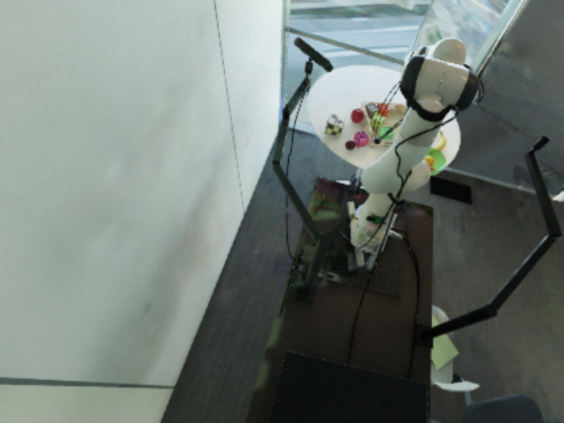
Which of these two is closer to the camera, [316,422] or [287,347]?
[316,422]

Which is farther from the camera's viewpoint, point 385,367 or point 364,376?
point 385,367

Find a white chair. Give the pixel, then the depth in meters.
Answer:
(439,377), 1.529 meters

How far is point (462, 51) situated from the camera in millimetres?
761

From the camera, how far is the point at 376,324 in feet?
3.63

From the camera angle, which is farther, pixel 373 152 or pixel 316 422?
pixel 373 152

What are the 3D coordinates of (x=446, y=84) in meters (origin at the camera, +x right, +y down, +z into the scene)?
(0.439, -0.341, 0.736)

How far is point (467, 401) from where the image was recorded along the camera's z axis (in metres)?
1.72

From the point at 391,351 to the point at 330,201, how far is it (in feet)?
2.22

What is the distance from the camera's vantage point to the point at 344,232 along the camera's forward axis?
129.0cm

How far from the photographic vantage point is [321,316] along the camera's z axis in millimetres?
1123

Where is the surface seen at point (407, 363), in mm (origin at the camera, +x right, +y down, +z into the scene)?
(456, 553, 1036)

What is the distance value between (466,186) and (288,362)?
2.65 m

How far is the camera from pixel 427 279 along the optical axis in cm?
119.5

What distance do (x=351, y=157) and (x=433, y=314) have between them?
108.7 cm

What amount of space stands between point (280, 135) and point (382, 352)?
84.9cm

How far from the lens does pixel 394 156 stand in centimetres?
89.2

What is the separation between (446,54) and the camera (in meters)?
0.77
